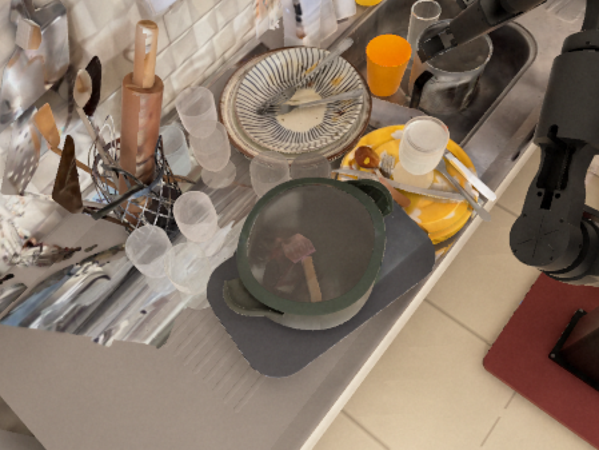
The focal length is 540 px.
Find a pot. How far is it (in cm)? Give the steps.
Pixel: (336, 255)
Endpoints: (237, 246), (385, 246)
Size in the image = 385 - 237 = 148 px
Actual size: about 19.7 cm
Depth = focal length * actual size / size in the image = 540 * 19.7 / 148 = 71.9 cm
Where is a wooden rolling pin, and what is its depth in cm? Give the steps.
Pixel: (142, 87)
Endpoints: (121, 101), (162, 102)
Size in the image = sqrt((162 - 121)^2 + (102 - 101)^2) = 41 px
Actual size: about 5.5 cm
Depth = focal length * actual size / size in the image = 540 * 5.5 / 41 = 72.4 cm
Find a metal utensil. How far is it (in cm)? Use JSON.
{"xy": [38, 71], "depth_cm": 73.4}
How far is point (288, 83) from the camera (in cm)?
104.0
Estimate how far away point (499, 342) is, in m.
1.634
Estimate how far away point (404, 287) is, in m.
0.778
